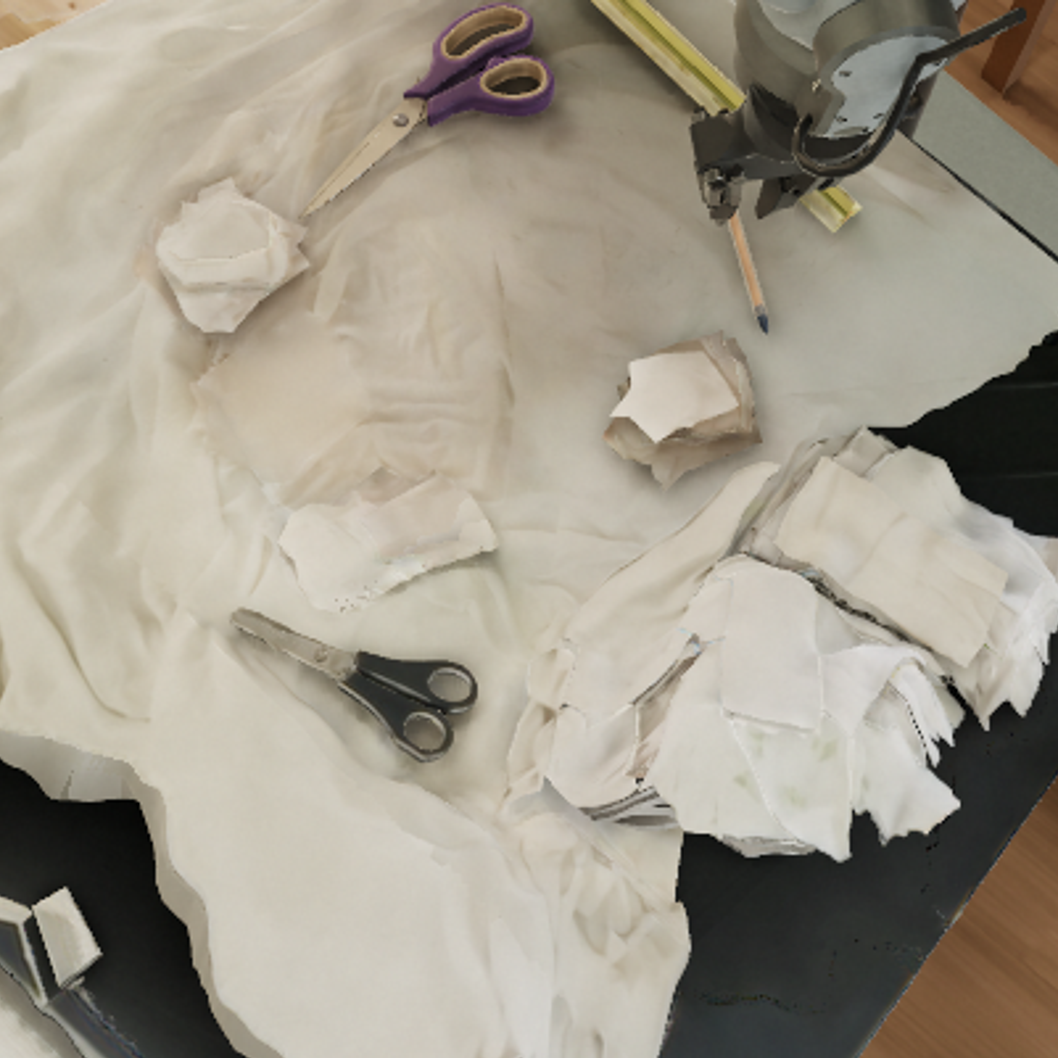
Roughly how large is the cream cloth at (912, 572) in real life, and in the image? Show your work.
Physical size ≈ 12.2 cm
Opposite edges: (797, 498), (989, 622)
Size in pixels = √((989 − 797)² + (622 − 498)²) = 229 px
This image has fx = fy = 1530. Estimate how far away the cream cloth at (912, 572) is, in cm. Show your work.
Depth = focal length × physical size / size in pixels = 1530 × 12.2 / 229 = 81.5 cm
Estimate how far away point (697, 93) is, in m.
0.93
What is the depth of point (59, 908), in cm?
74.1
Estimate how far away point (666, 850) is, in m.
0.79
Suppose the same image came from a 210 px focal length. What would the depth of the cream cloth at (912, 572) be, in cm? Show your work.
Depth = focal length × physical size / size in pixels = 210 × 12.2 / 229 = 11.2 cm
